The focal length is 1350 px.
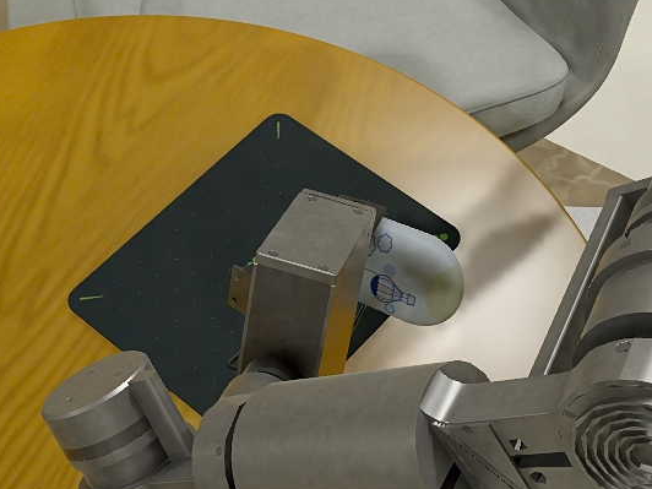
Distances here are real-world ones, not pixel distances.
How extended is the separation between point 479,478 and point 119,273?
2.042ft

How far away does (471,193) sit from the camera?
1.09 m

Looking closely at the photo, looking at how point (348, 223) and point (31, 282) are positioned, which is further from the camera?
point (31, 282)

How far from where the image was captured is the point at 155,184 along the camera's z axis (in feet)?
3.64

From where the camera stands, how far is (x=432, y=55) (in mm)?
1526

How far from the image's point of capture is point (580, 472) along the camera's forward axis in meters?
0.46

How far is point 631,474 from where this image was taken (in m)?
0.44

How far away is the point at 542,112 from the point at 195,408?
2.335 ft

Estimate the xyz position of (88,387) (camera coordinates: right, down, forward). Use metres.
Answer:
(-0.101, 0.061, 0.575)

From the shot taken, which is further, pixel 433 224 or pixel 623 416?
pixel 433 224

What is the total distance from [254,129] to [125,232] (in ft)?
0.47

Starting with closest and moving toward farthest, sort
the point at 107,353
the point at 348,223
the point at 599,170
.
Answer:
1. the point at 348,223
2. the point at 107,353
3. the point at 599,170

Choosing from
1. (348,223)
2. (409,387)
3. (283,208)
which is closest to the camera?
(409,387)

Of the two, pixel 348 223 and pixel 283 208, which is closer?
pixel 348 223

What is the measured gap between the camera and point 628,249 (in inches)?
18.30

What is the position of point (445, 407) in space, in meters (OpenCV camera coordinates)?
(0.042, 0.057, 0.474)

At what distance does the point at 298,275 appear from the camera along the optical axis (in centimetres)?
68.5

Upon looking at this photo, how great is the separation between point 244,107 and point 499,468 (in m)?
0.72

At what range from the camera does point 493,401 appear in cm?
46.4

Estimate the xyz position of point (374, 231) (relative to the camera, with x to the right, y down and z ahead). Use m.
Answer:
(0.029, -0.008, 0.812)

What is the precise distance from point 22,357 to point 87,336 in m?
0.05

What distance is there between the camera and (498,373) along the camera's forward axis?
3.280ft

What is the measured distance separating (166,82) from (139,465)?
25.51 inches
